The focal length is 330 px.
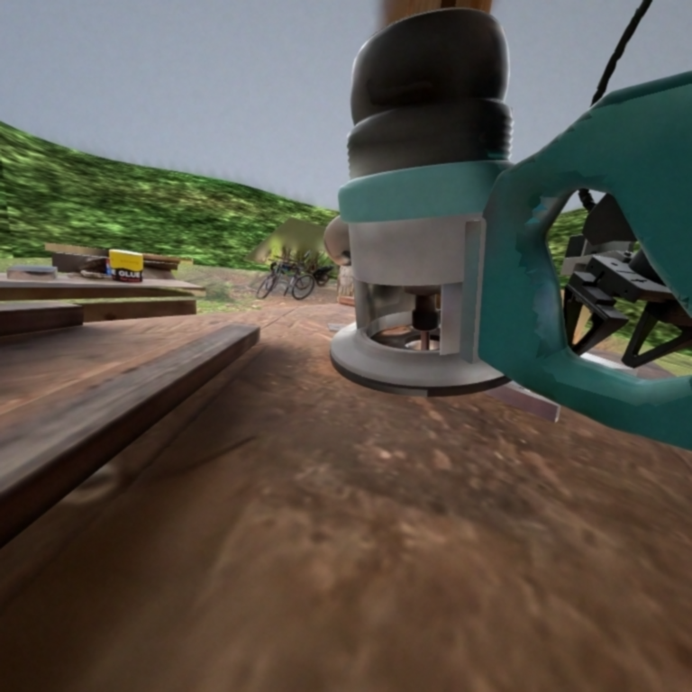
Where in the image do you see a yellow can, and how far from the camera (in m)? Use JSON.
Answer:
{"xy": [133, 261], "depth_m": 1.011}

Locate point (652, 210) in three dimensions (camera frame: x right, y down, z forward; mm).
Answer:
(114, -51, 123)

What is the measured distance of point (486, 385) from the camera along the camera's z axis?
0.652ft

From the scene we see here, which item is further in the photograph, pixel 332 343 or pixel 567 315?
pixel 567 315

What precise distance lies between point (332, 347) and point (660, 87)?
0.685ft

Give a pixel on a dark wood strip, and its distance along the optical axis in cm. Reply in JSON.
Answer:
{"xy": [89, 415], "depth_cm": 11.5}

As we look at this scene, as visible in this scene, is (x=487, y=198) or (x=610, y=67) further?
(x=610, y=67)

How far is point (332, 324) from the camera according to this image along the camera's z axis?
1.376 ft

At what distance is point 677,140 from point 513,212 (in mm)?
60

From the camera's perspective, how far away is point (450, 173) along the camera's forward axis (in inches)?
6.71

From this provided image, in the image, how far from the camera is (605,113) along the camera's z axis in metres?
0.126

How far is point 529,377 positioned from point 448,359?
48 mm

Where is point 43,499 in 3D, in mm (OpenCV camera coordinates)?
(-81, 41, 88)

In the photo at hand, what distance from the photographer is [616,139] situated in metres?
0.126

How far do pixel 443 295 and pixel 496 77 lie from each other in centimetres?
11.5

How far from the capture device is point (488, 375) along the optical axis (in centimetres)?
19.8

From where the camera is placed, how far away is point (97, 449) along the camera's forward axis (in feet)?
0.350

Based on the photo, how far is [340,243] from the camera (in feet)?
0.990
